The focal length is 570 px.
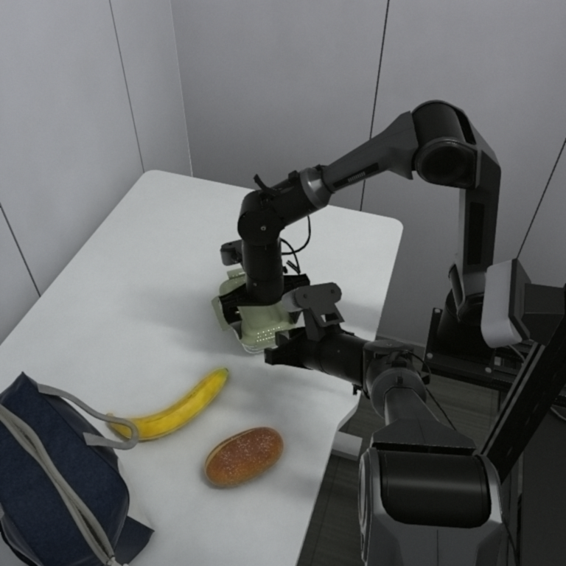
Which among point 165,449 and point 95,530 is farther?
point 165,449

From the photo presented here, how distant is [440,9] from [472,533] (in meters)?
1.07

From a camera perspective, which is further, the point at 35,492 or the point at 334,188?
the point at 334,188

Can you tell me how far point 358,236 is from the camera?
1187mm

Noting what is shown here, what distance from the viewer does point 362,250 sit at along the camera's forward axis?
1.16 meters

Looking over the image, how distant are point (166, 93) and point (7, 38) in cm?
55.4

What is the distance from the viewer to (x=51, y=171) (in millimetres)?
1045

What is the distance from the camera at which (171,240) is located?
3.854 feet

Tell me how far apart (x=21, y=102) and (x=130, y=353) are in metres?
0.45

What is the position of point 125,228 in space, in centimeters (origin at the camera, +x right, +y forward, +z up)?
(-33.1, 120.0, 11.4)

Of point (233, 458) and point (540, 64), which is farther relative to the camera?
point (540, 64)

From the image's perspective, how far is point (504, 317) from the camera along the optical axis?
450 millimetres

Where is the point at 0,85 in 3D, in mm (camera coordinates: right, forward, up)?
(-436, 880, 304)

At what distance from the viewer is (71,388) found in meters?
0.92

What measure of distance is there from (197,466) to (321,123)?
2.987 feet

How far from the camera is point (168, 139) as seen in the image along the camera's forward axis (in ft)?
4.80

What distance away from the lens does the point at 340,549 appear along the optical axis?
1.47 meters
